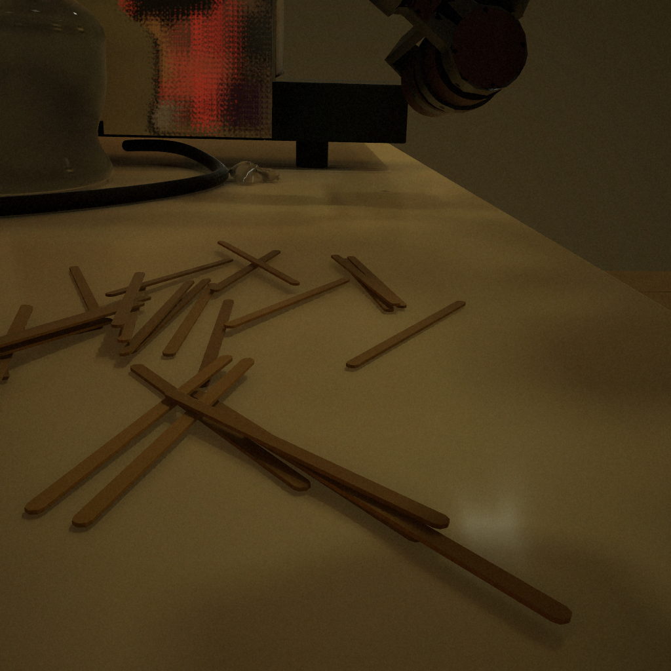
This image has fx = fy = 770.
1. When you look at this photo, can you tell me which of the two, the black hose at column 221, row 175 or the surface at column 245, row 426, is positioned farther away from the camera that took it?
the black hose at column 221, row 175
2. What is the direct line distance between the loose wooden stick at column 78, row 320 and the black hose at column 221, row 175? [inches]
18.9 inches
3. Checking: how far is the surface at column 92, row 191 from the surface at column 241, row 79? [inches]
13.0 inches
